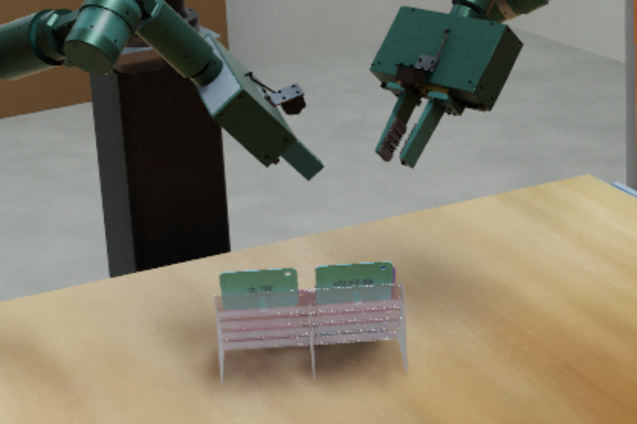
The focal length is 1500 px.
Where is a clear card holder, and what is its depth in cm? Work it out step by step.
Position in the image: (272, 328)
Edge pixels: (217, 340), (406, 327)
Size in the image = √((406 − 217)² + (340 − 327)²) = 189 px
Real size ≈ 20.7 cm
Distance = focal length × real size ÷ size in the image = 1500 × 20.7 ÷ 189 = 164.3 cm
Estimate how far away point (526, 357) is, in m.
1.625
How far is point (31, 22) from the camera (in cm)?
153.4
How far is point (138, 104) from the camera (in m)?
1.944
